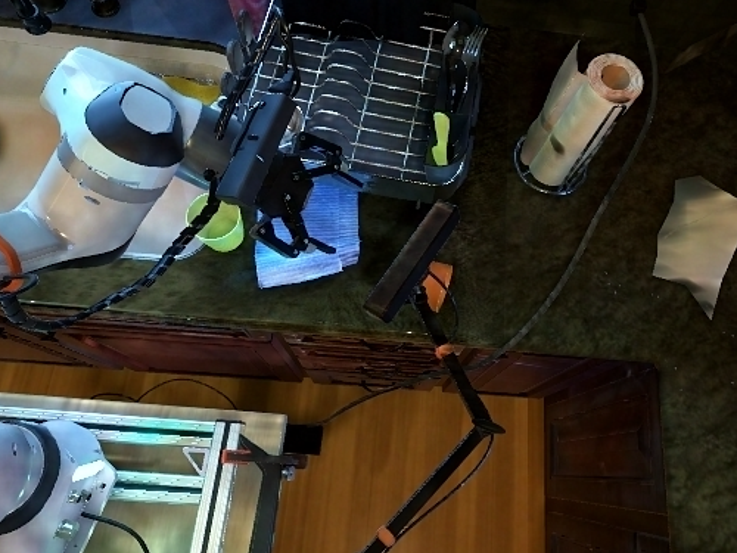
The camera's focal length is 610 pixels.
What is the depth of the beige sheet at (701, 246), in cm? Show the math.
True size ~ 13.1 cm
Endpoints: (660, 231), (732, 257)
Size in the image = sqrt((732 - 660)**2 + (257 - 231)**2) = 77 px
Depth = focal length * true size / size in the image = 610 * 13.1 / 77 = 103.8 cm
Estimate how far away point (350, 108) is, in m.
1.060
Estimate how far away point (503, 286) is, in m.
1.012
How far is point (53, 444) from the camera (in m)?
0.775
